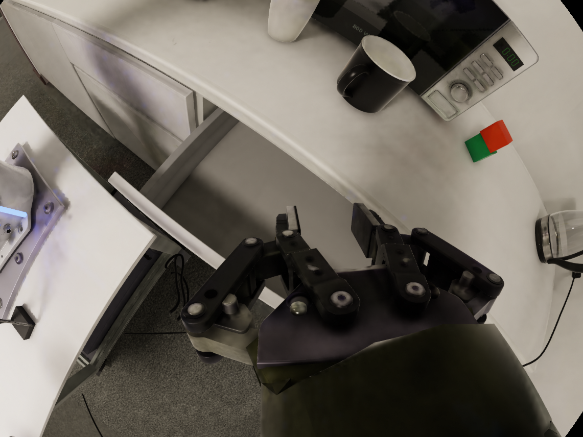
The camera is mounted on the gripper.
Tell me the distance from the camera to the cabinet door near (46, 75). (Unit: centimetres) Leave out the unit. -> 75.7
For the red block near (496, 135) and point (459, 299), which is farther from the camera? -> red block near (496, 135)
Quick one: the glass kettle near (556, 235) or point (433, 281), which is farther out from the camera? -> glass kettle near (556, 235)
